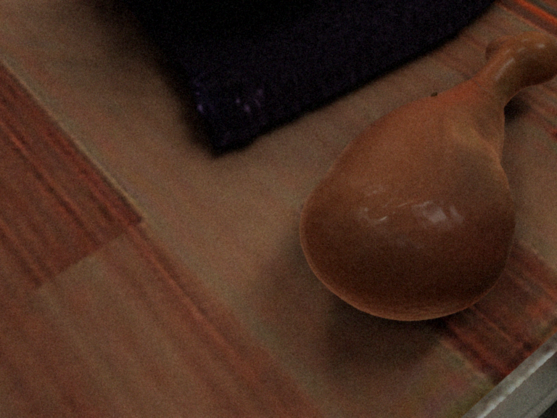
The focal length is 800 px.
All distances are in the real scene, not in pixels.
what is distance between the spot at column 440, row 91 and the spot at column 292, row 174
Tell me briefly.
I get 0.048 m.
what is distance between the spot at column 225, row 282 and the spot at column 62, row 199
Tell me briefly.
I get 0.051 m.
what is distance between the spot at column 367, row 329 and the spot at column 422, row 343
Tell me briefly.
I get 0.012 m.
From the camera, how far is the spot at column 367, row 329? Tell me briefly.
It's 0.172 m away.
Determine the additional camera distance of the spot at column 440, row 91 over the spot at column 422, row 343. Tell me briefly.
About 0.046 m further away.
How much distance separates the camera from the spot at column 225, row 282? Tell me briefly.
Estimated at 0.184 m.
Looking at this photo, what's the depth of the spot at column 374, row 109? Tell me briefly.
About 0.213 m.
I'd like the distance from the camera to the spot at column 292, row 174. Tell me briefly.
Close to 0.202 m.
